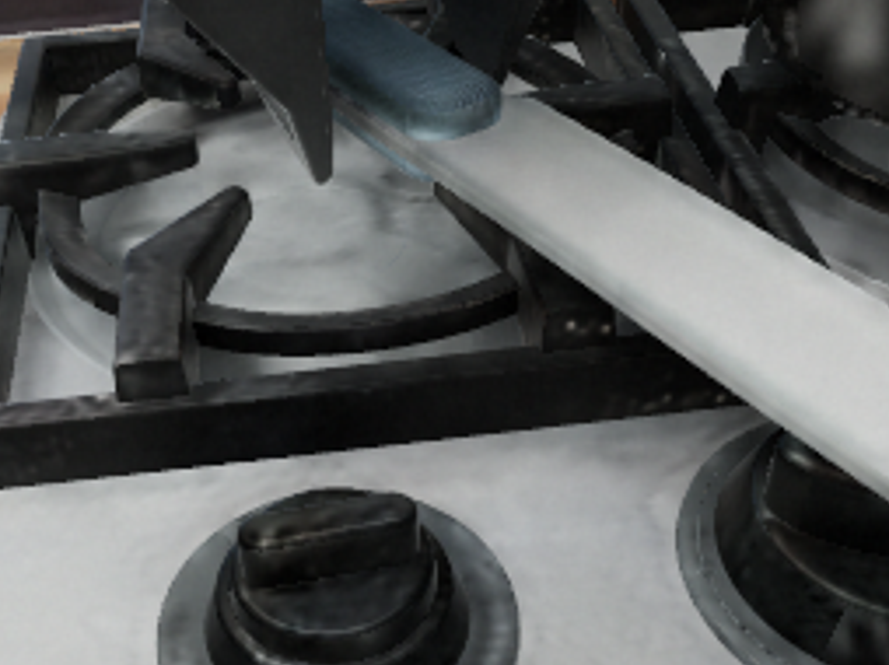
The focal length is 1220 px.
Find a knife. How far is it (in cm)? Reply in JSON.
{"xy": [852, 393], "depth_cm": 15.3}
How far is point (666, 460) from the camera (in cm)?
18.7
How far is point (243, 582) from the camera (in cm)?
15.5
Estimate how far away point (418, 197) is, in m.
0.26
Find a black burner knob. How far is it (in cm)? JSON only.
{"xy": [302, 631], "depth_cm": 14.9}
